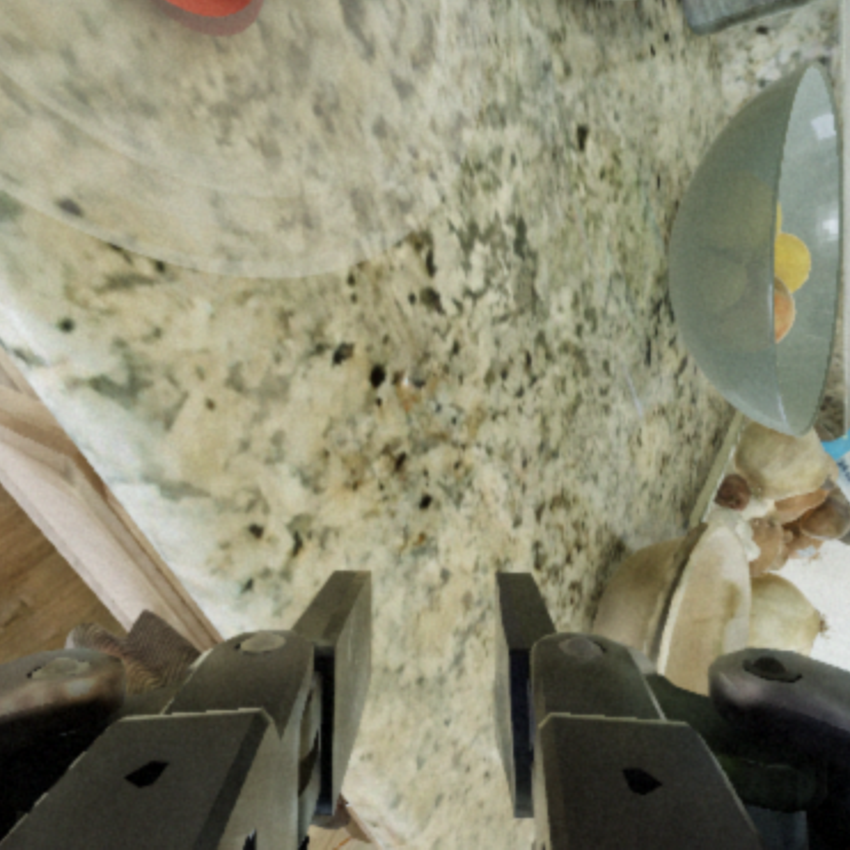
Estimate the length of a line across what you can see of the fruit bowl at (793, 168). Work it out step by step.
Physical span ≈ 23.5 cm
Edge pixels: (756, 93), (756, 421)
Span in the image = 421 - 93 = 328 px
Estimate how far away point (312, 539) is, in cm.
22.9
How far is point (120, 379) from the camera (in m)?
0.17
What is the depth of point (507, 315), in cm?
32.0
